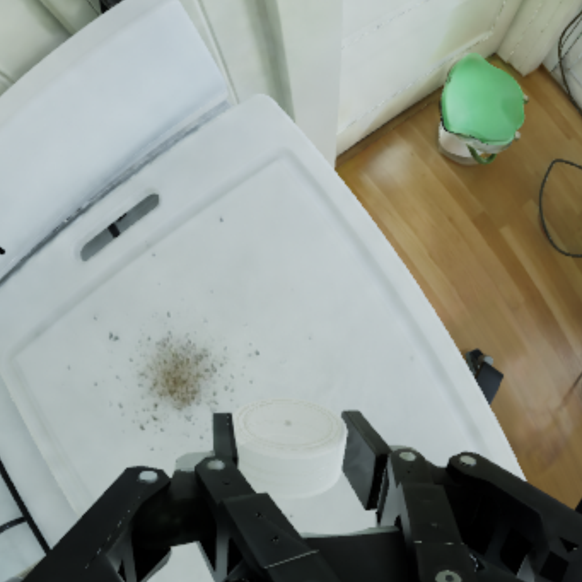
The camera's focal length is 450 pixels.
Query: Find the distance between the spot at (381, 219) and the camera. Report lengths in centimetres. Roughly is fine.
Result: Roughly 126 centimetres from the viewpoint.
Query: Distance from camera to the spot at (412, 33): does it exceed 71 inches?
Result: no
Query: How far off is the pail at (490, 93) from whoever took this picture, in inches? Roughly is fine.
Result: About 41 inches from the camera.
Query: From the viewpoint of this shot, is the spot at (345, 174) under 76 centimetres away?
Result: no
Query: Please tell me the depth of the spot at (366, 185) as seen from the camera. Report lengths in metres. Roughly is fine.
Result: Depth: 1.28 metres.
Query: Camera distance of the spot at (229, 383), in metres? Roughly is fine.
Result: It's about 0.28 metres away.
